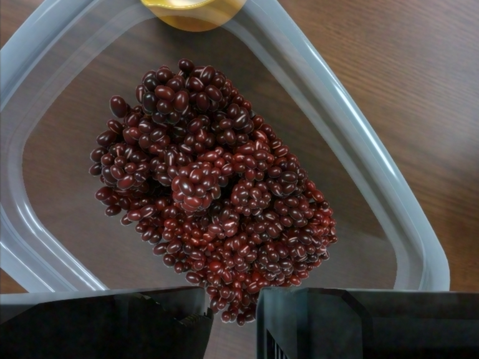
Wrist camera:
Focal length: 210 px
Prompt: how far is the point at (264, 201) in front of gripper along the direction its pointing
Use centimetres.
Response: ~1.9 cm.

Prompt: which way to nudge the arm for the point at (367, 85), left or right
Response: Right.

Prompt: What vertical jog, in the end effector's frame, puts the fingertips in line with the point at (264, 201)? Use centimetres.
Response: Up: 4.1 cm.

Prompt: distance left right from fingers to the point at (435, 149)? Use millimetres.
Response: Right: 128 mm.

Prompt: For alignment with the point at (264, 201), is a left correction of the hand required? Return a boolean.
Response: False

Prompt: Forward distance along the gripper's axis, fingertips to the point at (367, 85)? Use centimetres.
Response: ~3.3 cm.

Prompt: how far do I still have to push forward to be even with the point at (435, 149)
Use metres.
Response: ~0.046 m.

